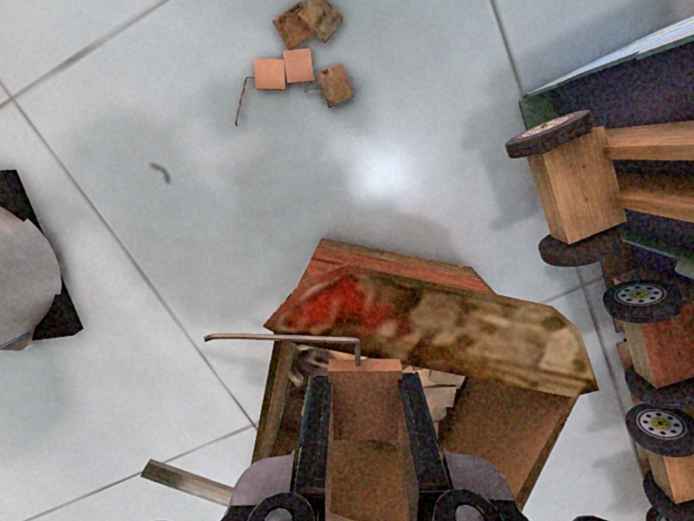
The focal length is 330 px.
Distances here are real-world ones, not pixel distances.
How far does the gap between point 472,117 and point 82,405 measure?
1.747 feet

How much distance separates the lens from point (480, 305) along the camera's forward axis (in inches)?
6.00

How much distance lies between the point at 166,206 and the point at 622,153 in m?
0.363

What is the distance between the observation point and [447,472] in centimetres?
7.6

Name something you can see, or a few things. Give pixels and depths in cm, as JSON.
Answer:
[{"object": "brown square tile", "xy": [321, 26], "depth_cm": 26.1}]

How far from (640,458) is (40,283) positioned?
70.3 centimetres

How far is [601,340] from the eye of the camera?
361mm

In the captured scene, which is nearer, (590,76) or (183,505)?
(590,76)

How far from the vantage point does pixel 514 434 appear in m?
0.206

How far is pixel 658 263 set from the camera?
29.4cm

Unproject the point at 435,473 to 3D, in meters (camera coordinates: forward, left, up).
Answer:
(0.067, -0.018, -0.042)

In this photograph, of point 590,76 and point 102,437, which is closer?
point 590,76

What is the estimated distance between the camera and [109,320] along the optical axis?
36.1 centimetres

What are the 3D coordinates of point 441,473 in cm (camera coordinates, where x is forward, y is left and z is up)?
(6.7, -1.9, -4.2)

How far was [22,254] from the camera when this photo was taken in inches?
11.98

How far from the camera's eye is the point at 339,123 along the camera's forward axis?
0.966 ft

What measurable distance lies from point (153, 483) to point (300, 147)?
465mm

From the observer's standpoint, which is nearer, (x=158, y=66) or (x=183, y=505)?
(x=158, y=66)
